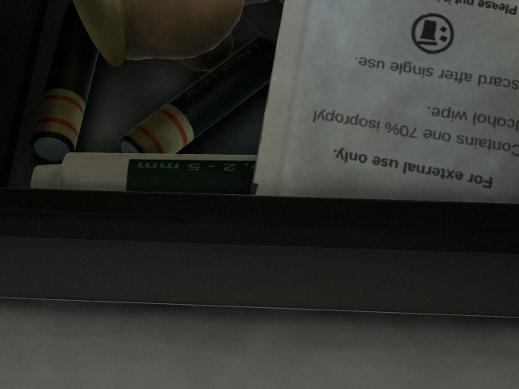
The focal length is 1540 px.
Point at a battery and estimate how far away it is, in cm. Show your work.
Location: (197, 116)
Endpoints: (189, 85), (216, 122)
Span in pixels = √((216 − 189)² + (122 − 85)²) = 46 px
Real span ≈ 1.0 cm
Depth = focal length × real span / span in pixels = 1540 × 1.0 / 46 = 33.5 cm
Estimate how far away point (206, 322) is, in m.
0.323
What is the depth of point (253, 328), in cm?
32.2
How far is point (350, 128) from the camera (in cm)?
31.4
